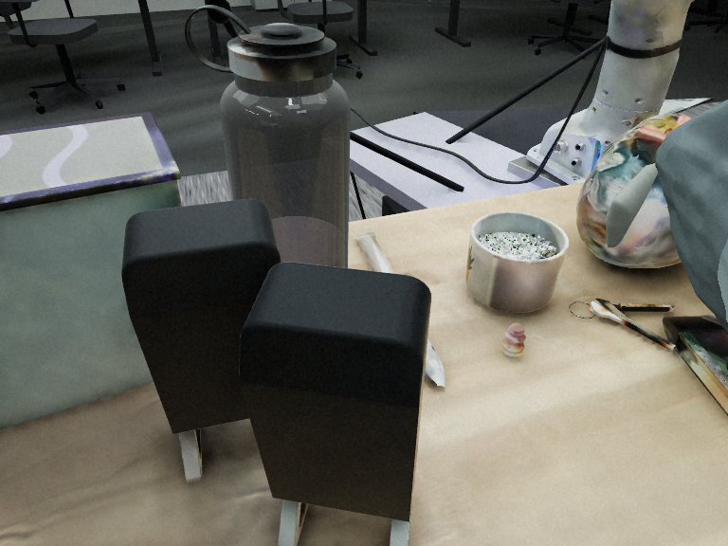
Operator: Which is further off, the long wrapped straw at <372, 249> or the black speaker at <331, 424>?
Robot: I think the long wrapped straw.
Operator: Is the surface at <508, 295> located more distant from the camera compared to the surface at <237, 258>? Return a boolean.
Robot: True
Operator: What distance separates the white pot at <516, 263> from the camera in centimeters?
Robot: 41.6 centimetres, roughly.
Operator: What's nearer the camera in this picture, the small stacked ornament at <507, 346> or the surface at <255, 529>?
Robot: The surface at <255, 529>.
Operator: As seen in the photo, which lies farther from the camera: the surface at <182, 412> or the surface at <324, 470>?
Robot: The surface at <182, 412> is more distant.
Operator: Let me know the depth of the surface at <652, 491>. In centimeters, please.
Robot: Its depth is about 31.8 centimetres.
